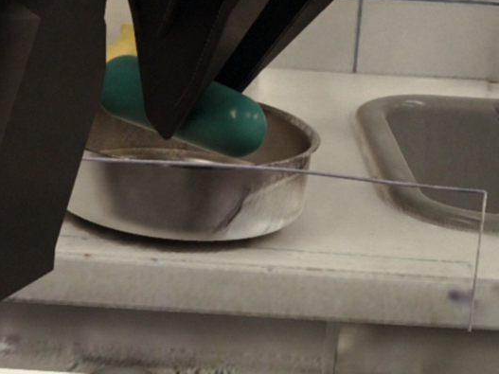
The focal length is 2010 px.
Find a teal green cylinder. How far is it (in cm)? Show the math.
Pixel: (218, 108)
Endpoints: (211, 152), (239, 92)
Apparent size = sqrt((239 - 211)^2 + (152 - 92)^2) = 66 px
Actual size: about 2.3 cm
Distance from the camera = focal length * actual size / apparent size = 2010 * 2.3 / 66 = 70.0 cm
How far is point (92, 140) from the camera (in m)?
0.741
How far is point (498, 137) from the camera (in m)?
0.887
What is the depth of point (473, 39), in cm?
93.5
